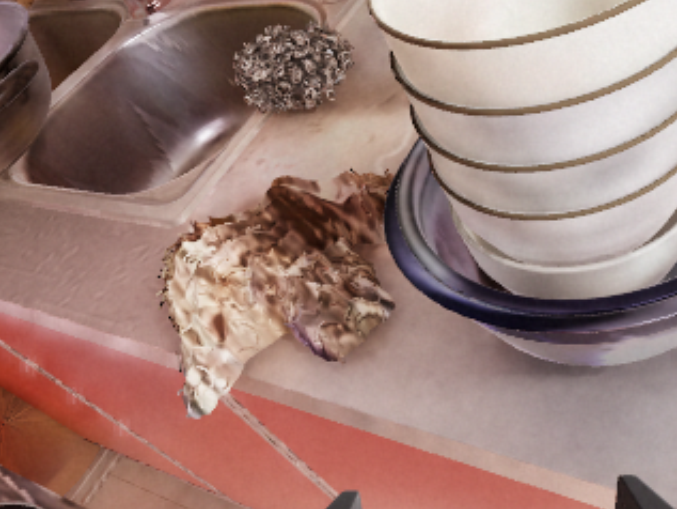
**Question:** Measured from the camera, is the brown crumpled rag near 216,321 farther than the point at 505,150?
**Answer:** Yes

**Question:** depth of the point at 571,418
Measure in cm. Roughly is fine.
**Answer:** 27 centimeters

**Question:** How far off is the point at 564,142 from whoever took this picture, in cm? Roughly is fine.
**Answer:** 20 centimeters

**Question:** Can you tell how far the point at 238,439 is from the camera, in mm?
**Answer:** 668 millimeters

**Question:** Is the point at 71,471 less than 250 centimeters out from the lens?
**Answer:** Yes

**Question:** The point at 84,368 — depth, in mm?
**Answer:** 731 millimeters

